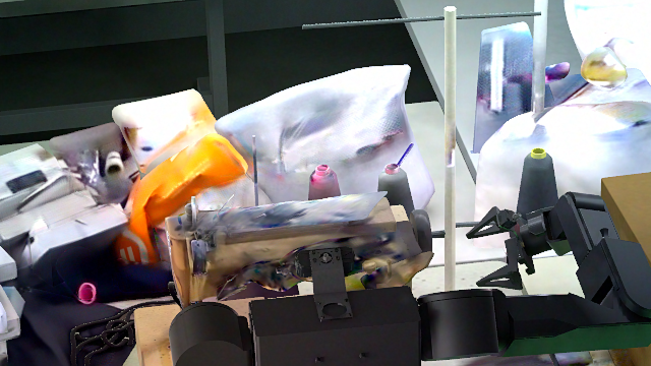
**Question:** What distance separates the black looped cord near <87, 340> from the camera? Reply in plain English.
**Answer:** 4.79 m, roughly.

**Question:** Quick one: depth of the spot at <74, 249>? Reply in plain English.
**Answer:** Looks like 4.95 m.

**Question:** Checking: how far is the black looped cord near <87, 340> from the spot at <362, 363>? Reply in plain English.
**Answer:** About 0.99 m, straight-line.

**Question:** Compute the depth of the spot at <381, 278> in camera coordinates. Reply in plain English.
**Answer:** I'd estimate 4.46 m.

**Question:** Check if the spot at <584, 148> is closer to camera than the spot at <362, 363>. Reply YES or NO.
**Answer:** NO.

**Question:** At what distance from the camera does the spot at <211, 276> appear? Reply in plain English.
**Answer:** 4.45 m or so.

**Question:** How far from the spot at <74, 249> is the spot at <442, 235>? Reply in plain English.
**Answer:** It comes to 0.73 m.

